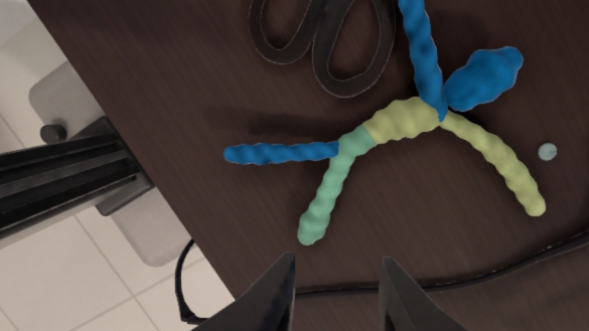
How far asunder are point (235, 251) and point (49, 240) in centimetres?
112.4

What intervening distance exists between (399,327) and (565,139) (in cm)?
14.8

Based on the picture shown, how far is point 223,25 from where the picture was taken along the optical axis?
7.42 inches

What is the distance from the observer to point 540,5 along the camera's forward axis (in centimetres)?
16.6

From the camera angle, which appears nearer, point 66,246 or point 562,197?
point 562,197

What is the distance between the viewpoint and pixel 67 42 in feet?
0.662

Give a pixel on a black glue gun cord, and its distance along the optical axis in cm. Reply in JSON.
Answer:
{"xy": [558, 250], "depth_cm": 18.0}

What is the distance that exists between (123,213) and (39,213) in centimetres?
34.8

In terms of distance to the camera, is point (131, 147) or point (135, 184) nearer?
point (131, 147)

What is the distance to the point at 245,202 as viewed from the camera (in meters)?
0.205

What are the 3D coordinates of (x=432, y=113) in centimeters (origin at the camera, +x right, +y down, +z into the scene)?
(6.0, -2.3, 16.7)

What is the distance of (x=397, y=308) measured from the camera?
0.276 ft

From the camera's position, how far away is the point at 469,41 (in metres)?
0.173

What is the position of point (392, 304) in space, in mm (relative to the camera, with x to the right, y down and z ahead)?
(23, 33, 90)

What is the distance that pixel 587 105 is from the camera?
0.171 meters

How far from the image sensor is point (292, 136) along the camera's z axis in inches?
7.65

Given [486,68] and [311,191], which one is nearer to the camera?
[486,68]

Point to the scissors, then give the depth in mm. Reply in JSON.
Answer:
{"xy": [325, 1], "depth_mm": 172}

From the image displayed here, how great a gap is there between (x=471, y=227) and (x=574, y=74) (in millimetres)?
83
